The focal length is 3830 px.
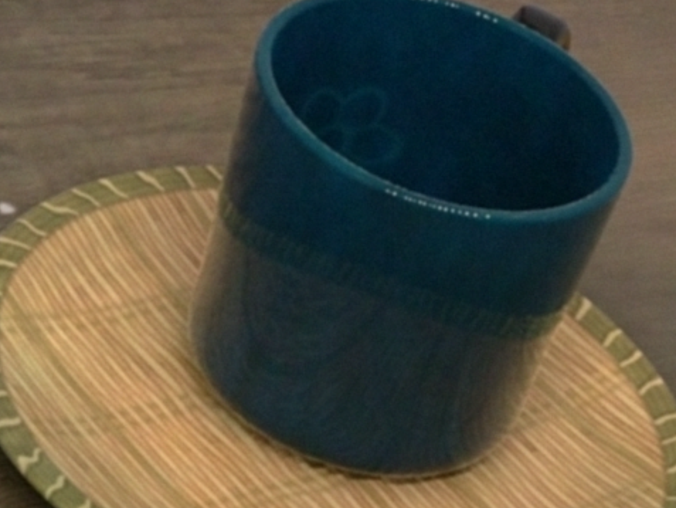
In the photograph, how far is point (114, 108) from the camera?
1019mm

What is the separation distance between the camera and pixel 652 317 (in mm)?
1003

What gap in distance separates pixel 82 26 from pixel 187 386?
0.17m

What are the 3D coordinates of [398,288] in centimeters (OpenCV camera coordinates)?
(1.4, 0.8, 86.1)

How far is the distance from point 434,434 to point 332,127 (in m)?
0.09

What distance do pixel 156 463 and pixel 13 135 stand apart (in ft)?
0.47

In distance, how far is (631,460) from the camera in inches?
36.64

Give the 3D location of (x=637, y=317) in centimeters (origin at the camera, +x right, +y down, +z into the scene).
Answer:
(7.8, 1.7, 100.1)

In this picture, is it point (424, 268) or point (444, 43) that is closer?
point (424, 268)

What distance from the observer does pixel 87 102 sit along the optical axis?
101.8 centimetres

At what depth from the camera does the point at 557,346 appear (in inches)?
37.91

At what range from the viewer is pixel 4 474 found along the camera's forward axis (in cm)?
88.2

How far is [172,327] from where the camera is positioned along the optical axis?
0.93m

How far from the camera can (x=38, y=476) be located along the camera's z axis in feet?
2.82

